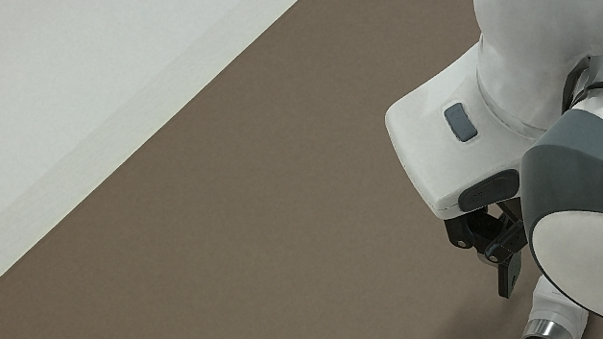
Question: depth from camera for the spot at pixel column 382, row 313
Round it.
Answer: Close to 1.16 m.

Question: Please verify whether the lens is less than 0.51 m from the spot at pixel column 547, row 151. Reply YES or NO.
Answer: NO.

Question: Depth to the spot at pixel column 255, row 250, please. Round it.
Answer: It's about 1.19 m away.

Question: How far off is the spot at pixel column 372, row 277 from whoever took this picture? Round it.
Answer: It's 1.17 m away.

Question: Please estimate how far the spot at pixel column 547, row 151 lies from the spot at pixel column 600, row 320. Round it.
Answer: Straight line: 0.35 m.

